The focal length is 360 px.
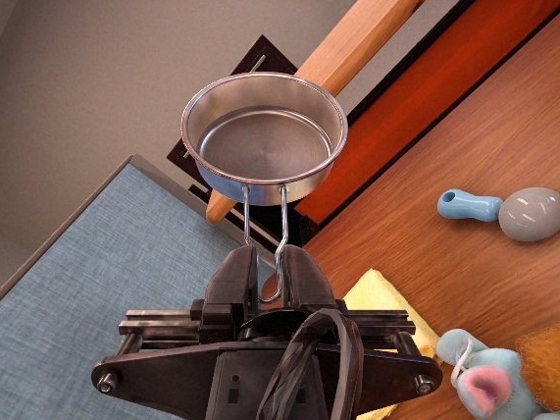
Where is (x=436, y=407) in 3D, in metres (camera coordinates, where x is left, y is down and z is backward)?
(-0.088, 0.111, -0.202)

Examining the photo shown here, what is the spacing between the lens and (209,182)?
0.21 meters

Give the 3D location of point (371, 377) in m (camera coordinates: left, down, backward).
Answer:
(-0.026, 0.049, -0.105)

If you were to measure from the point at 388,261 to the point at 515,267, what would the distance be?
10.2 cm

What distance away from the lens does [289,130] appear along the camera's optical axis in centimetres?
25.0

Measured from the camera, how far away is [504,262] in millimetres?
226

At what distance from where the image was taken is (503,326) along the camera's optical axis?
20.2 cm

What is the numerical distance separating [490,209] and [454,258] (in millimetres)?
41

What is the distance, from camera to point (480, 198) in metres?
0.25

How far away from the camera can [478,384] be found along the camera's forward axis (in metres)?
0.15

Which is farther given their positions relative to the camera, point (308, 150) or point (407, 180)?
point (407, 180)

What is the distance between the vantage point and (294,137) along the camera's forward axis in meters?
0.24

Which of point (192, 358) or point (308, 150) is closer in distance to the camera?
point (192, 358)

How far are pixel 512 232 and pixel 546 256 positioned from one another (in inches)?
0.86

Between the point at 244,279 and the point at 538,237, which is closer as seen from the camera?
the point at 244,279

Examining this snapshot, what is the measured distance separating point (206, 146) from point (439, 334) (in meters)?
0.19

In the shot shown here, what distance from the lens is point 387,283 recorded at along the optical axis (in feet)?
0.94
